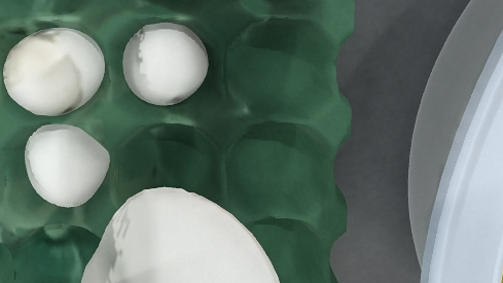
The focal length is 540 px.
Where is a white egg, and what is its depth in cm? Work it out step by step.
Location: (166, 68)
Edge pixels: (122, 63), (208, 63)
Size in the image = 208 - 122 = 86 px
Real size ≈ 4.2 cm
Depth = focal length × real size / size in the image = 540 × 4.2 / 86 = 26.4 cm
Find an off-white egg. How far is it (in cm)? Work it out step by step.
Location: (32, 69)
Edge pixels: (23, 39), (86, 102)
Size in the image = √((86 - 23)² + (102 - 39)²) = 89 px
Real size ≈ 4.1 cm
Depth = focal length × real size / size in the image = 540 × 4.1 / 89 = 24.9 cm
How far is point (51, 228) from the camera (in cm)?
29.5
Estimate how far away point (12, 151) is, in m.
0.261
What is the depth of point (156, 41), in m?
0.249
